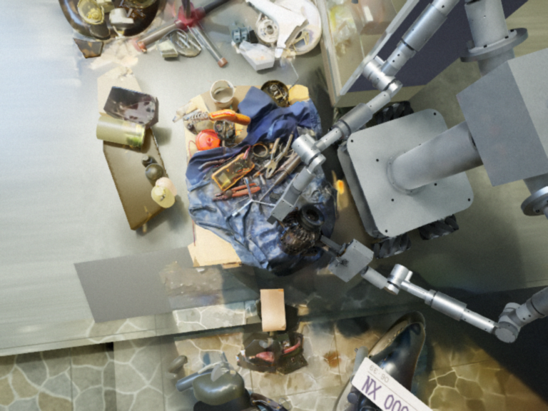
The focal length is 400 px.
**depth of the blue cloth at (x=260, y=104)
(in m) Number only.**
1.43

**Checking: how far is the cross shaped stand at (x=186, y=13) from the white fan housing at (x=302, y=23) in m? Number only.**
0.56

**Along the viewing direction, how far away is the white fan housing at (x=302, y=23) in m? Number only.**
1.94

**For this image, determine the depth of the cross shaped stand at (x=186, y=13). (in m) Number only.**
1.90

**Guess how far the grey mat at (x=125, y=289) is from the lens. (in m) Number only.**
1.80

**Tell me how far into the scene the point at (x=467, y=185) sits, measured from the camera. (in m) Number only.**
1.80

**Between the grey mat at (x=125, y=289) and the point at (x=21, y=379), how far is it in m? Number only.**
0.61

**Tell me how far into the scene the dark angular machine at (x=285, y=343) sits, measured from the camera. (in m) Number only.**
1.91

